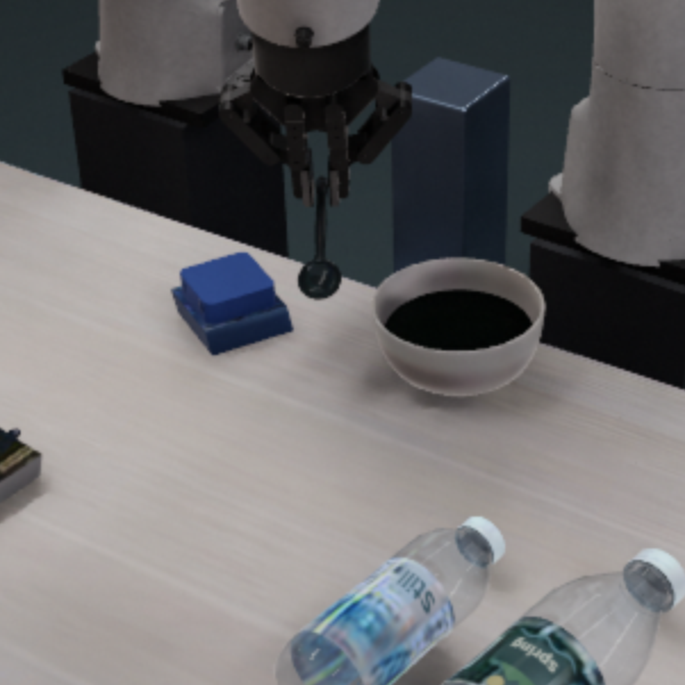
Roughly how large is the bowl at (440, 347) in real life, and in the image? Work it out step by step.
Physical size ≈ 11.3 cm
Edge pixels: (373, 326), (541, 326)
Apparent size = 541 - 373 = 168 px
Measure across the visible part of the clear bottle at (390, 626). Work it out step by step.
Physical size ≈ 5.2 cm
Edge pixels: (357, 587), (417, 659)
Apparent size = √((417 - 357)² + (659 - 587)²) = 94 px
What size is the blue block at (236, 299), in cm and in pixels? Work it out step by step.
Physical size ≈ 7.3 cm
Edge pixels: (182, 317), (274, 288)
Apparent size = √((274 - 182)² + (317 - 288)²) = 96 px
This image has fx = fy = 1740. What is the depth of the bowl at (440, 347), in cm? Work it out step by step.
Distance from the camera = focal length × physical size / apparent size = 1740 × 11.3 / 168 = 117.0 cm
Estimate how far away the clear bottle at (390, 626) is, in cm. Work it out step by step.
Distance from the camera = focal length × physical size / apparent size = 1740 × 5.2 / 94 = 96.3 cm
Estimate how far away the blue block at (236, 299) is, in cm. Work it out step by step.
Distance from the camera = focal length × physical size / apparent size = 1740 × 7.3 / 96 = 132.3 cm
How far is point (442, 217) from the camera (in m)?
1.59
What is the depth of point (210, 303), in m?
1.24
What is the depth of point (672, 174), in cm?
128.2
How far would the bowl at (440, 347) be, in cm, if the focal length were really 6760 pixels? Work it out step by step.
Distance from the camera = focal length × physical size / apparent size = 6760 × 11.3 / 168 = 454.7 cm
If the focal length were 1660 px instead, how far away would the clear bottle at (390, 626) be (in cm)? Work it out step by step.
Distance from the camera = focal length × physical size / apparent size = 1660 × 5.2 / 94 = 91.8 cm
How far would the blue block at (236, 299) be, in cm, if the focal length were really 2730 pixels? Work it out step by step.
Distance from the camera = focal length × physical size / apparent size = 2730 × 7.3 / 96 = 207.6 cm
